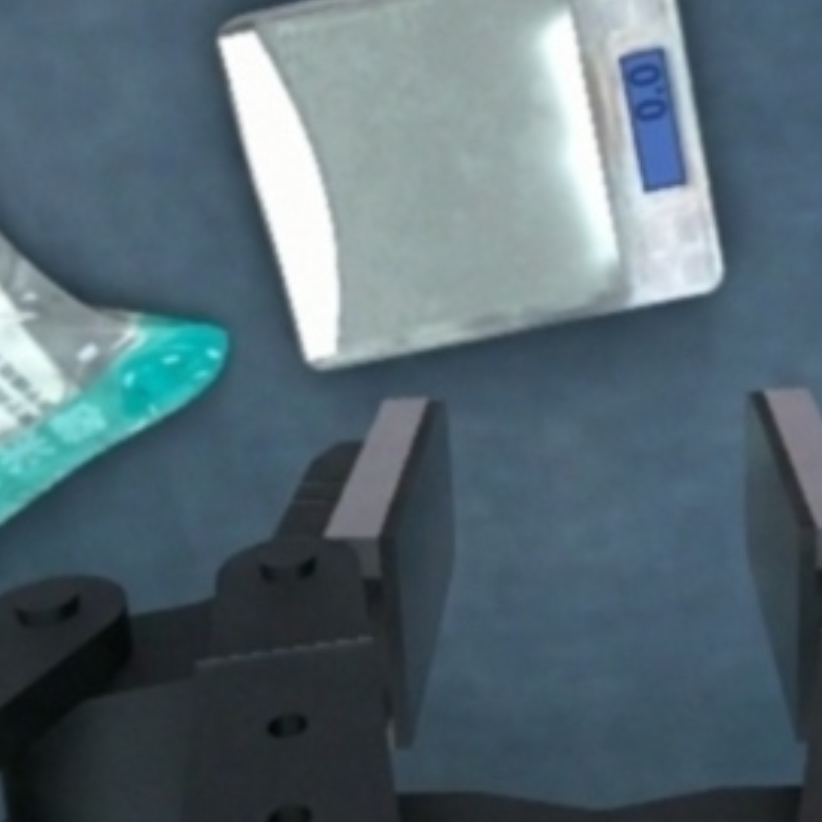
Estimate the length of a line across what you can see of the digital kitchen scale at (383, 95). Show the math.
Physical size ≈ 12.5 cm
Edges: (258, 196), (694, 103)
Apparent size = √((694 − 258)² + (196 − 103)²) = 446 px
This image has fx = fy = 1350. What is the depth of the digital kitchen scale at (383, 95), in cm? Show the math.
Distance from the camera = focal length × physical size / apparent size = 1350 × 12.5 / 446 = 37.8 cm
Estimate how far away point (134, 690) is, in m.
0.11
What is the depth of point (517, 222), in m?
0.38
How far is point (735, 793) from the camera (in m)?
0.09
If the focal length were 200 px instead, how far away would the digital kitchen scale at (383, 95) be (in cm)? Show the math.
Distance from the camera = focal length × physical size / apparent size = 200 × 12.5 / 446 = 5.6 cm
